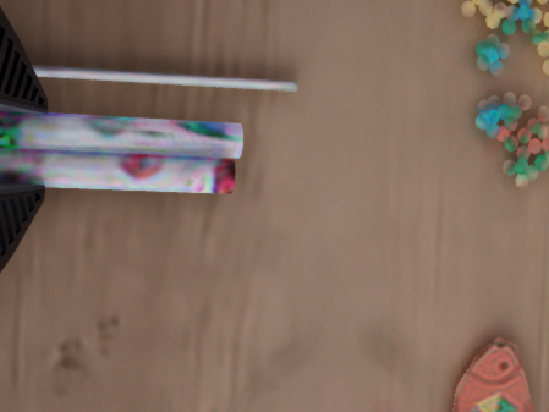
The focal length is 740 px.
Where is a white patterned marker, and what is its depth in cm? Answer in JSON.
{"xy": [191, 168], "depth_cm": 21.1}
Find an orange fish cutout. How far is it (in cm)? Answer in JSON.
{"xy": [498, 389], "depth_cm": 27.9}
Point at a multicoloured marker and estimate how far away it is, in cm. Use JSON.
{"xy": [137, 132], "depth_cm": 20.9}
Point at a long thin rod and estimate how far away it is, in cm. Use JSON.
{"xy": [206, 81], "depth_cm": 24.3}
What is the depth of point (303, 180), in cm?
25.8
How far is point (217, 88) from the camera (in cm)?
24.8
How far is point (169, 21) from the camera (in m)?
0.24
